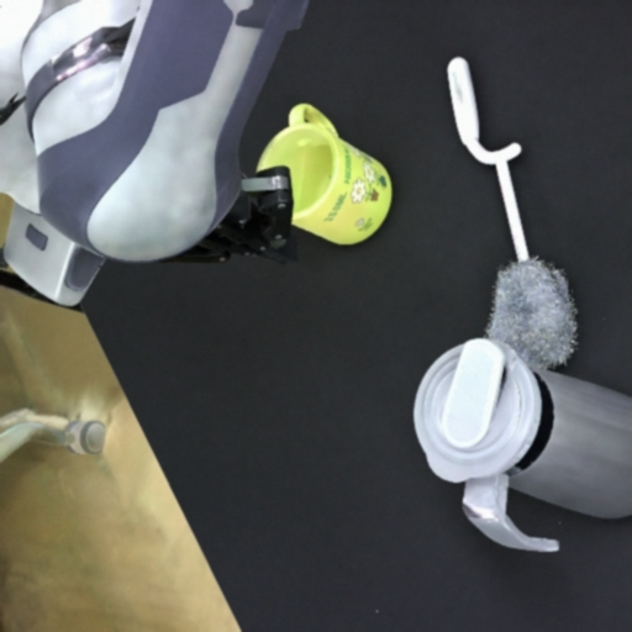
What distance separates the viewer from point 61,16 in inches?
26.63

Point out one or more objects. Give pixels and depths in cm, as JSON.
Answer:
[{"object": "yellow-green mug", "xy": [368, 191], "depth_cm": 120.2}, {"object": "scrubber brush", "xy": [544, 314], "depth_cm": 106.8}]

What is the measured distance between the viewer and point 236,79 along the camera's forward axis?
0.610 metres

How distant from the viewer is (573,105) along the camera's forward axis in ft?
3.775

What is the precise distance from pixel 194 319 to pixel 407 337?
0.812 feet

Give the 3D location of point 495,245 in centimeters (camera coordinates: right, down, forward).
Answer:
(15.3, -6.0, 116.4)

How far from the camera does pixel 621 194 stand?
1.107 meters

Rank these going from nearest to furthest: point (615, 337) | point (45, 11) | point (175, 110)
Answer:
point (175, 110), point (45, 11), point (615, 337)

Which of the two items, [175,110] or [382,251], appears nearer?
[175,110]

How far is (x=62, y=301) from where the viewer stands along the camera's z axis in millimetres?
819

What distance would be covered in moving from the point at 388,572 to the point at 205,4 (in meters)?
0.688

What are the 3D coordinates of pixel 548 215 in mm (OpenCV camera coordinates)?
(194, -84, 1141)

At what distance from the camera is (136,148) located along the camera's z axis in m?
0.628

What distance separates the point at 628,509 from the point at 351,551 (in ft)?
0.871

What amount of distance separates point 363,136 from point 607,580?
468mm

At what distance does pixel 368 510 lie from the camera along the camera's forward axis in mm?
1180

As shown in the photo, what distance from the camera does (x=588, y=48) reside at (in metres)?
1.154

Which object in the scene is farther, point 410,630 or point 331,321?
point 331,321
